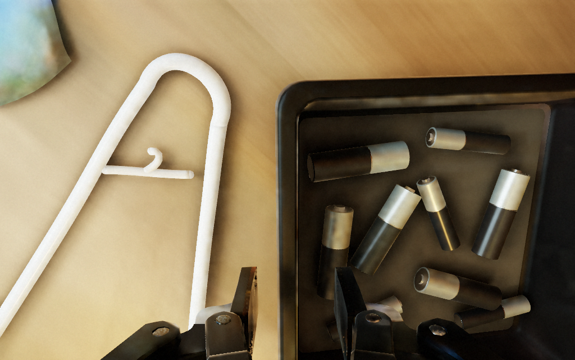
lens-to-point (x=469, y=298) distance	9.7 inches.
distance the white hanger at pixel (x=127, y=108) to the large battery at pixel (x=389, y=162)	5.0 inches.
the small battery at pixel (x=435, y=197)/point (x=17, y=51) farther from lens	The small battery at pixel (x=435, y=197).
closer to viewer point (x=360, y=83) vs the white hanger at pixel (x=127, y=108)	Point (x=360, y=83).
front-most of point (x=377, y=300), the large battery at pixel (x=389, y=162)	The large battery at pixel (x=389, y=162).
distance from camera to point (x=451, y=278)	9.6 inches.
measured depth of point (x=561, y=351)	9.7 inches.
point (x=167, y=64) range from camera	7.8 inches.
